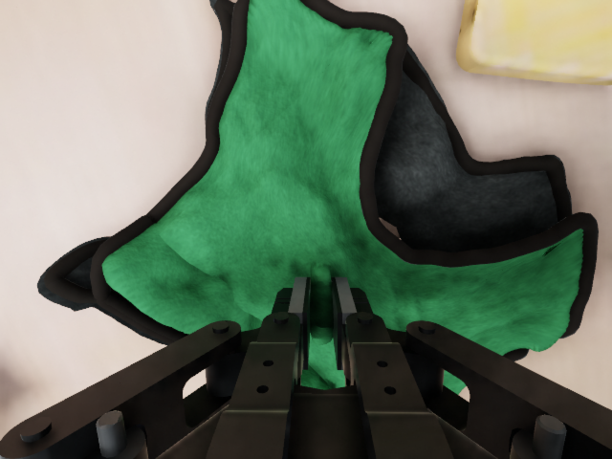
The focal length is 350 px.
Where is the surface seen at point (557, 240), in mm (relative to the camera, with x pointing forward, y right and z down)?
(143, 103, 4)

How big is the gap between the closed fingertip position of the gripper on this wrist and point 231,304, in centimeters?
4.4

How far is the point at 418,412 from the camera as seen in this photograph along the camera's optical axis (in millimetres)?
66

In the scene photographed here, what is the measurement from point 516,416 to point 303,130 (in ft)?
0.387

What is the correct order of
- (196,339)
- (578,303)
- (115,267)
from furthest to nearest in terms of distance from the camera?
1. (578,303)
2. (115,267)
3. (196,339)

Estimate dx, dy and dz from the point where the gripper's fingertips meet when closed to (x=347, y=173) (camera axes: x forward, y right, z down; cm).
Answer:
(-0.4, 1.1, -5.6)

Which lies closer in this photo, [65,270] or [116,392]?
[116,392]

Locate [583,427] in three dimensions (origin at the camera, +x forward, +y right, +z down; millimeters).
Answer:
(69, 54, 39)

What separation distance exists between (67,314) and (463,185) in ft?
0.728

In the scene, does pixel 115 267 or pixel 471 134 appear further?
pixel 471 134

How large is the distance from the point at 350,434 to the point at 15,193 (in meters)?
0.206

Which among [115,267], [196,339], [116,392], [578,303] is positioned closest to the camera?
[116,392]

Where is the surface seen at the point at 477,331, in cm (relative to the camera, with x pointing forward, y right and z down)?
(16.0, 7.8, 4.6)

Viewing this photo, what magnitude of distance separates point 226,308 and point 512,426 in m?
0.118

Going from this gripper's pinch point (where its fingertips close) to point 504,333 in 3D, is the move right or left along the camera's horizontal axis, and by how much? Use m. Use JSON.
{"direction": "right", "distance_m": 0.089}

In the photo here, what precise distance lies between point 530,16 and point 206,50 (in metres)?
0.134

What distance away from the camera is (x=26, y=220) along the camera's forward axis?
18.7 cm

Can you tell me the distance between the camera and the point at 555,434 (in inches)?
2.67

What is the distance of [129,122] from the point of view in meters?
0.171

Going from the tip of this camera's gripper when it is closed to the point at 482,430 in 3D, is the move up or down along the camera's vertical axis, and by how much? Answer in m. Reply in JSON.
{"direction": "down", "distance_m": 0.017}

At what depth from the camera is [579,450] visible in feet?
0.224

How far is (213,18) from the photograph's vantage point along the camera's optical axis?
6.23 inches

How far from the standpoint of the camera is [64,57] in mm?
166

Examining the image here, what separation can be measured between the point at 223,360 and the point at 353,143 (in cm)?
9.5

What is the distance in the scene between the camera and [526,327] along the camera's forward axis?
169 millimetres

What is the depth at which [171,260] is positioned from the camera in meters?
0.154
